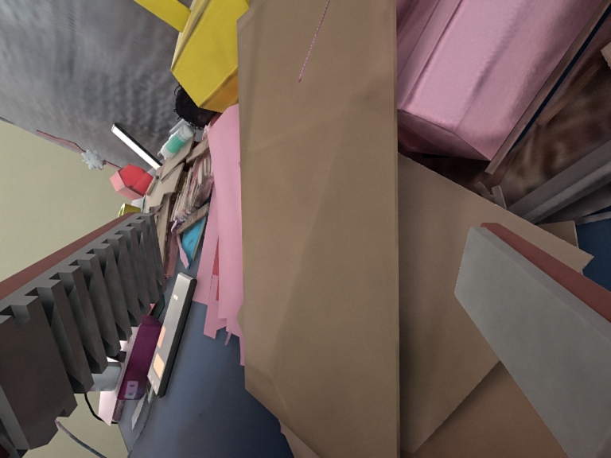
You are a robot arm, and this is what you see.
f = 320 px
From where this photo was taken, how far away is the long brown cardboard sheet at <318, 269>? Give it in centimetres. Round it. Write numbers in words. nineteen centimetres
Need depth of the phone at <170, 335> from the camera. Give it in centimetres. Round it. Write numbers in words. forty-four centimetres
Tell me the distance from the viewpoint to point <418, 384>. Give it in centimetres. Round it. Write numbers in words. fifteen centimetres
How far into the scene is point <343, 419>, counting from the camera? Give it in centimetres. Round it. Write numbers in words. seventeen centimetres
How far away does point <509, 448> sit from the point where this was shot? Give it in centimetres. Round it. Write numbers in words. twelve centimetres
